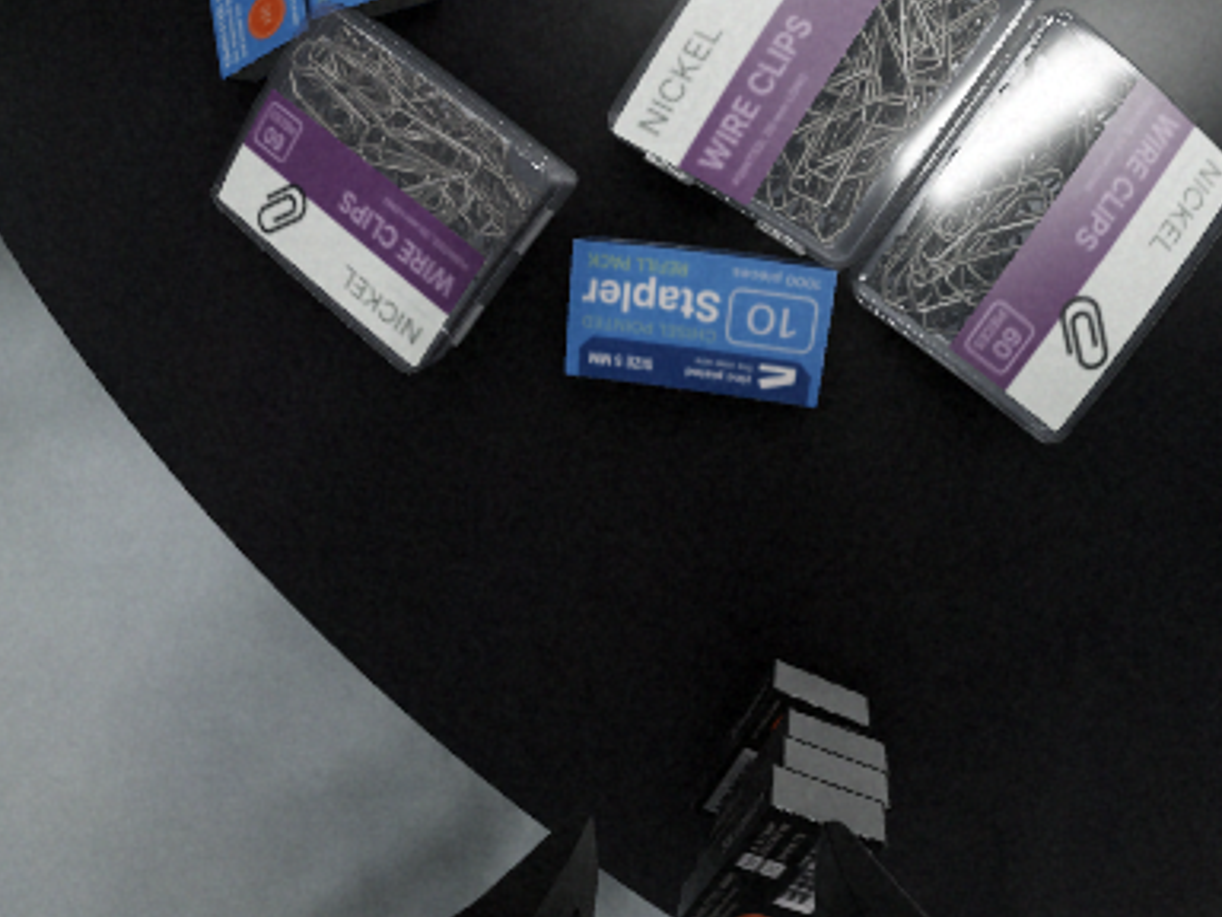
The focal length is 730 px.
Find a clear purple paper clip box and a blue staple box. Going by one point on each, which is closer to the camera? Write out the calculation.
Clear purple paper clip box: pixel (1042, 148), depth ≈ 10.5 cm
Blue staple box: pixel (634, 319), depth ≈ 13.7 cm
Depths: 10.5 < 13.7
Answer: clear purple paper clip box
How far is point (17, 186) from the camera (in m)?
0.144
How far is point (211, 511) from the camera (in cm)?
18.4
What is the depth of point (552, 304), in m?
0.151
